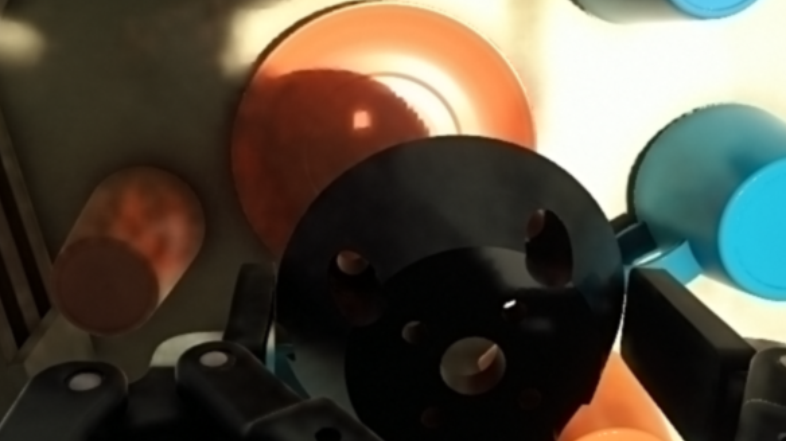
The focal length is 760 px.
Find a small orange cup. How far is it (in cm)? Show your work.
Pixel: (132, 248)
Opposite edges: (77, 219), (174, 283)
Size in pixels = √((174 - 77)² + (283 - 219)²) = 116 px
Physical size ≈ 3.4 cm
Distance from the camera = focal length × physical size / size in pixels = 760 × 3.4 / 116 = 22.3 cm
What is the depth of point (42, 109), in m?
0.25
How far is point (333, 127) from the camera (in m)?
0.25
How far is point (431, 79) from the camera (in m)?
0.24
